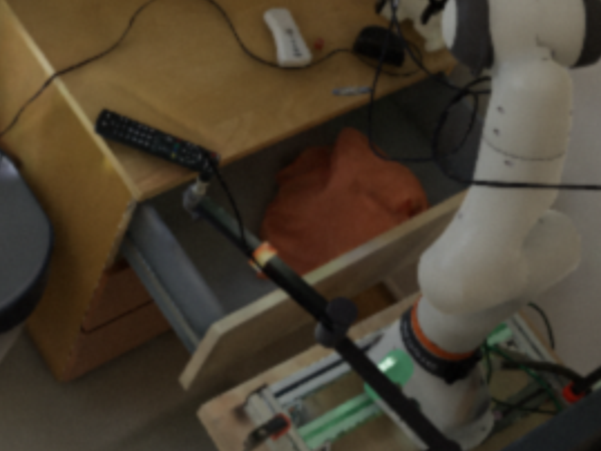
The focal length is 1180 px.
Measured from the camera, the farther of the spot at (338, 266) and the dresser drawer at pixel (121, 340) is the dresser drawer at pixel (121, 340).
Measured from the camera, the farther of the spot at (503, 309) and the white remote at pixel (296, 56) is the white remote at pixel (296, 56).
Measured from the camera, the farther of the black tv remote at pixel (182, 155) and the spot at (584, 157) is the spot at (584, 157).
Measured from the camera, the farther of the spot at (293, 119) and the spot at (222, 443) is the spot at (293, 119).
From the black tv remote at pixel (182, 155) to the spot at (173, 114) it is ten centimetres.
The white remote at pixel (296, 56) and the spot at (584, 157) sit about sixty-two centimetres from each other.
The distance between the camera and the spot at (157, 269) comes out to two hundred four centimetres.
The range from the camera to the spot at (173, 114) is two hundred two centimetres.
